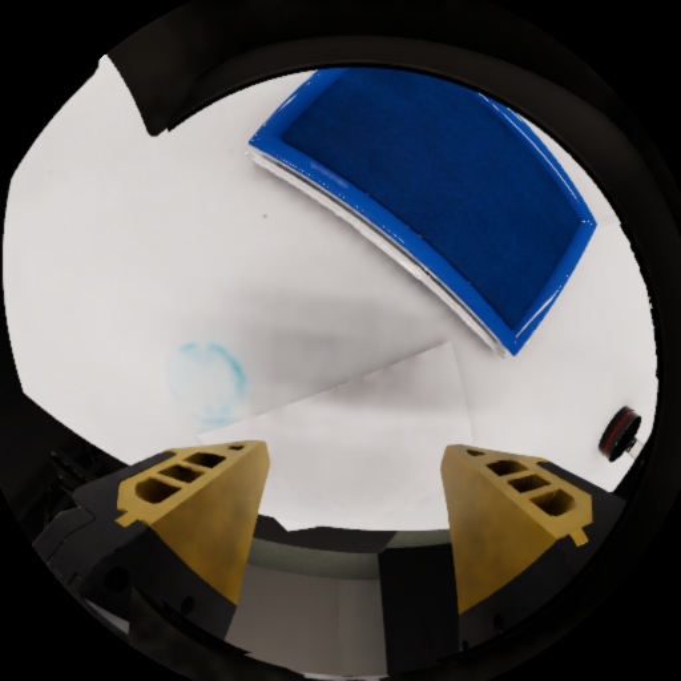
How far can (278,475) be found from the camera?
13.4 cm

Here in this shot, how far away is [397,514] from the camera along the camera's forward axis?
5.77 inches

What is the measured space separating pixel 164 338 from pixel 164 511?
97mm

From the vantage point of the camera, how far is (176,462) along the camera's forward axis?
0.189 feet

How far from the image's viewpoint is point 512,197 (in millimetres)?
71

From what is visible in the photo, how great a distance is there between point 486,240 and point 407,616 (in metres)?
1.826

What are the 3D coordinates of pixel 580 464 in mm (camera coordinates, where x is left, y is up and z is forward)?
(-223, -116, 142)

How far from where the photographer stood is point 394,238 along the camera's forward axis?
77 millimetres

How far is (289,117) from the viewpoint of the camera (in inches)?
2.52

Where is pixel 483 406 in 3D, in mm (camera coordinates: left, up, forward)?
(-76, -35, 118)

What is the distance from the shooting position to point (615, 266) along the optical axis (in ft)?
0.293

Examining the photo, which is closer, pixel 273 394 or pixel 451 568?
pixel 273 394

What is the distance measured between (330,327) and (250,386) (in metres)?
0.048

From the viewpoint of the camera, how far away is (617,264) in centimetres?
8.8

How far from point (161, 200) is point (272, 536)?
630 millimetres

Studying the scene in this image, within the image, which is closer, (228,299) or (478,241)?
(478,241)

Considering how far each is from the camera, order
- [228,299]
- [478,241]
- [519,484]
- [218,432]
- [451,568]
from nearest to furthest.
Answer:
1. [519,484]
2. [478,241]
3. [228,299]
4. [218,432]
5. [451,568]
